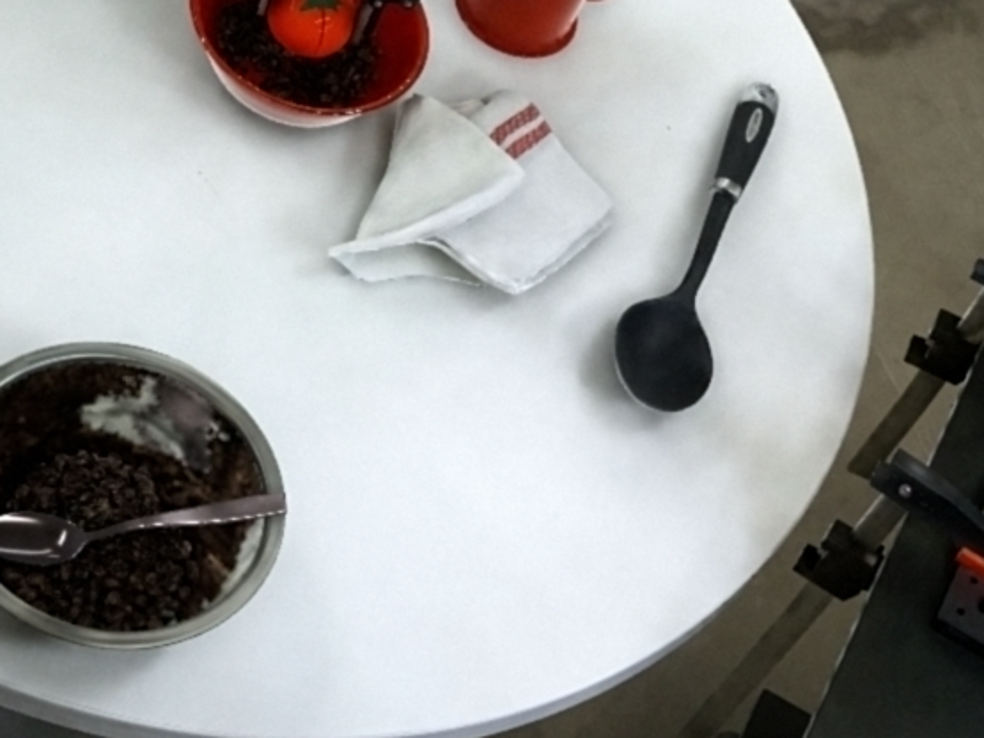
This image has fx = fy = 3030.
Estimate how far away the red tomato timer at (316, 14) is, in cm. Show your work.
Real span ≈ 5.7 cm
Edges: (267, 14), (354, 14)
Span in pixels = 354 − 267 = 87 px
Distance = focal length × real span ÷ span in pixels = 3030 × 5.7 ÷ 87 = 198.5 cm
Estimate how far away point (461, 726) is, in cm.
179.1
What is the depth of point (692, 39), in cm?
218.6
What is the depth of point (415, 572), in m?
1.842
